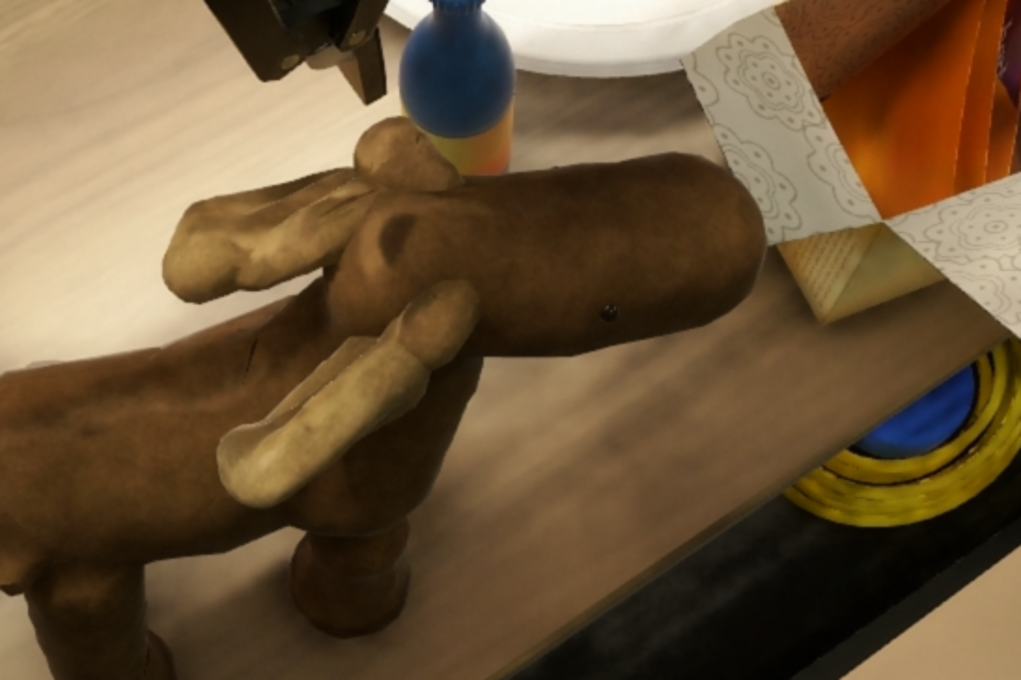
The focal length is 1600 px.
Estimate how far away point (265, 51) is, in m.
0.35
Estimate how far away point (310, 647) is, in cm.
44.8
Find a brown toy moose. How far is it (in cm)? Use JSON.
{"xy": [529, 249], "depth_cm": 31.4}
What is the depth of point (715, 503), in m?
0.46
